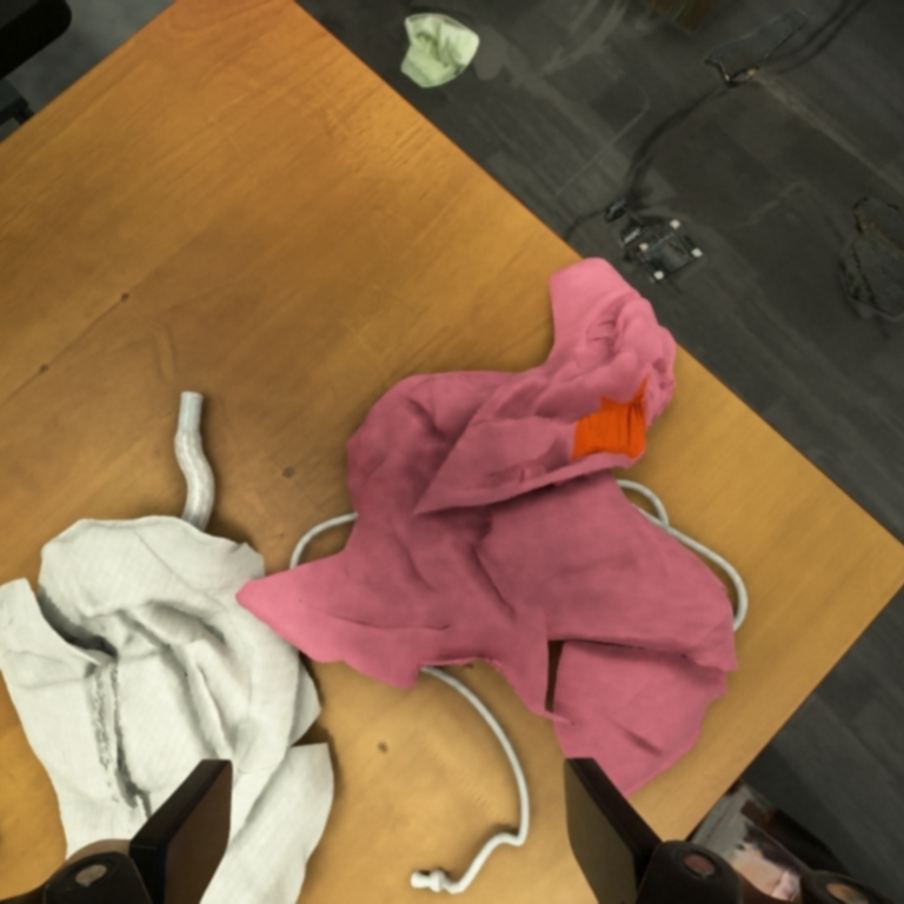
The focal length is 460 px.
forward distance from the jaw tips along the gripper's axis to the pink shirt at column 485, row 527 = 99 millimeters
the pink shirt lateral offset from the fingertips = Right 44 millimeters
the point at column 270, row 546 L-R distance from jaws = Left 76 millimeters
the thick white rope at column 188, row 432 left or right of hand = Left
